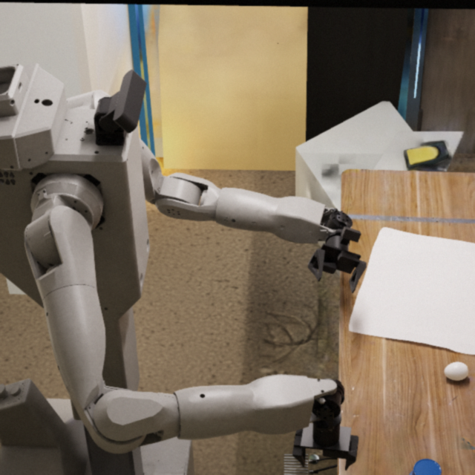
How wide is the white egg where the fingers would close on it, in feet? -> 0.2 ft
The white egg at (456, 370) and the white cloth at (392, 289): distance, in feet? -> 1.1 ft
